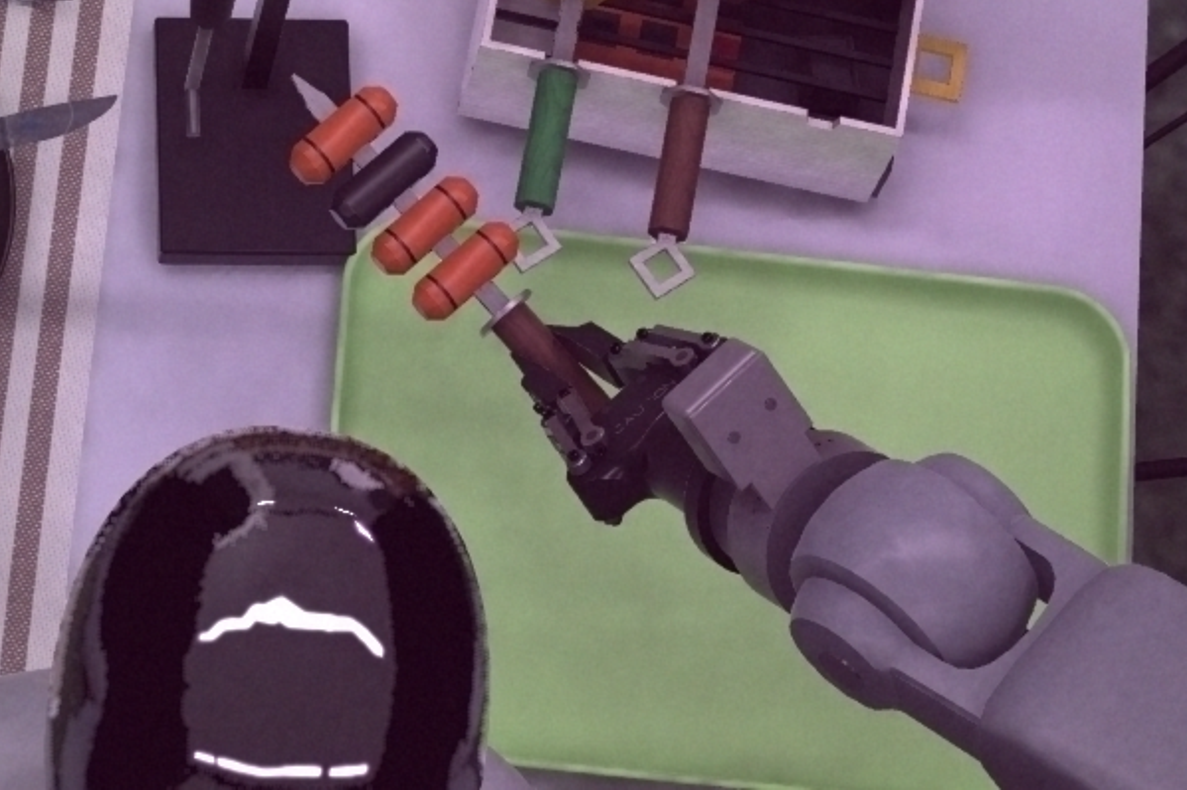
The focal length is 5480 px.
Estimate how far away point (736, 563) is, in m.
2.222
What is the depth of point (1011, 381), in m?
2.589
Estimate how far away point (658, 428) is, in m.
2.287
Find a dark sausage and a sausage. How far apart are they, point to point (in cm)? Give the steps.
Dark sausage: pixel (367, 195), depth ≈ 240.7 cm
Sausage: pixel (440, 212), depth ≈ 240.9 cm
Offset in the image plane ≈ 3.3 cm
Depth offset = 240.9 − 240.7 = 0.2 cm
Total distance = √(offset in the image plane² + depth offset²) = √(3.3² + 0.2²) = 3.3 cm
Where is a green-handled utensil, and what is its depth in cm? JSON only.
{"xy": [545, 129], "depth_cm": 250.5}
